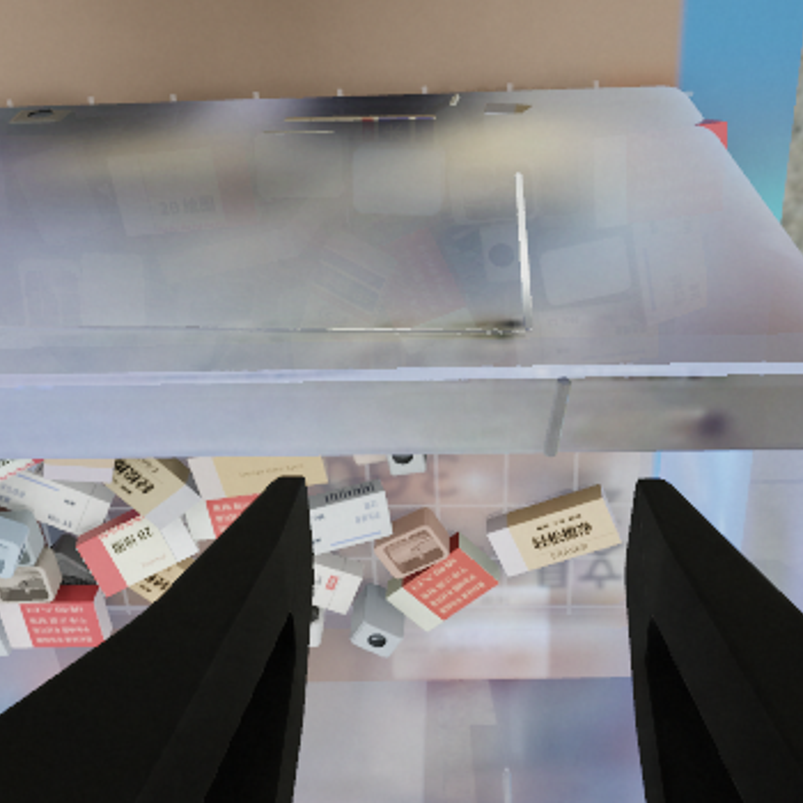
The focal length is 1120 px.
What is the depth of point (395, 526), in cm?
48.2
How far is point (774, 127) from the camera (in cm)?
38.8
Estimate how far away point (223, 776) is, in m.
0.105
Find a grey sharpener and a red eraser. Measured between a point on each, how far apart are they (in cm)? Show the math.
Grey sharpener: at (375, 618), depth ≈ 48.9 cm
Red eraser: at (44, 625), depth ≈ 49.7 cm
Offset across the image ≈ 14.7 cm
Depth offset = 49.7 − 48.9 = 0.8 cm
Straight-line distance = √(offset across the image² + depth offset²) = √(14.7² + 0.8²) = 14.7 cm
